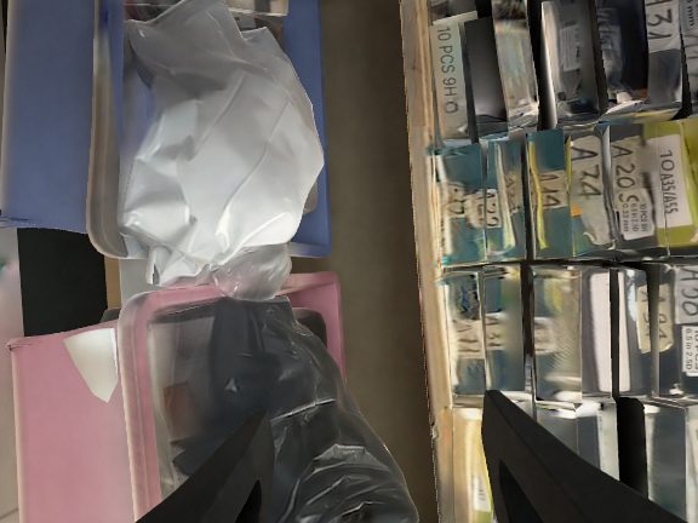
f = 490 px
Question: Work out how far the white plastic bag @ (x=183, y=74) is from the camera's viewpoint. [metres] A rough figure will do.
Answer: around 0.36 m

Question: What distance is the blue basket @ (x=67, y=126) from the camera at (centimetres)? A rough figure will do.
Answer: around 37 cm

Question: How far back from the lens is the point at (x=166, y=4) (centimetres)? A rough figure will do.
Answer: around 42 cm

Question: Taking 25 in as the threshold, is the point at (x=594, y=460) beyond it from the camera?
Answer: no

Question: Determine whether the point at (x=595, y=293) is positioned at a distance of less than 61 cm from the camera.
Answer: yes

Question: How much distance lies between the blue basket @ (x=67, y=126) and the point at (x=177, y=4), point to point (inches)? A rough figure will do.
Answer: around 6 in

